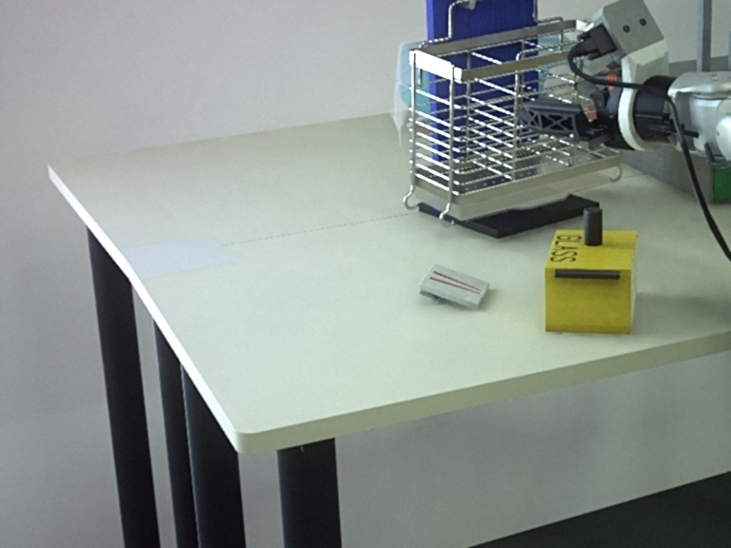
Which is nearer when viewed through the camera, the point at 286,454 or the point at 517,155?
the point at 286,454

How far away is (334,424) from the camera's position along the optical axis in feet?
3.35

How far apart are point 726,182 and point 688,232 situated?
99 millimetres

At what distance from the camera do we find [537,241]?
4.428ft

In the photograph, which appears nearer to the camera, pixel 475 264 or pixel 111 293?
pixel 475 264

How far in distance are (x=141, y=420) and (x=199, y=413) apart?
0.44 m

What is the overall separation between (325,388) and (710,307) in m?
0.32

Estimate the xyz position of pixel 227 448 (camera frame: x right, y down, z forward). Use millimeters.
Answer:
(-126, 159, 1365)

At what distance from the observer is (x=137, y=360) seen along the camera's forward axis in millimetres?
1747

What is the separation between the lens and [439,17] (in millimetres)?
1362

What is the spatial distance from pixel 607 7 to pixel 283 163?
57.3 centimetres

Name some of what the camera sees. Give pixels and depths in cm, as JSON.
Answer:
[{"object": "box", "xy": [572, 277], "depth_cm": 111.7}, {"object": "wire basket", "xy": [498, 183], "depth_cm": 138.5}, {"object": "chopstick sign", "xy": [466, 296], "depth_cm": 120.0}]

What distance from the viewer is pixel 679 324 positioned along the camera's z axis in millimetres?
1142

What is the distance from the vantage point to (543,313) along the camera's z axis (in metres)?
1.18

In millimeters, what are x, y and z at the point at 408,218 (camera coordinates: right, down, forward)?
(41, -53, 1435)

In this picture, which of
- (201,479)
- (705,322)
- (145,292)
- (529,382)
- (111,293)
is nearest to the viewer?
(529,382)

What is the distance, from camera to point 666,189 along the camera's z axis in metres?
1.48

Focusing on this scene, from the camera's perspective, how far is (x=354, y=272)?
1.29m
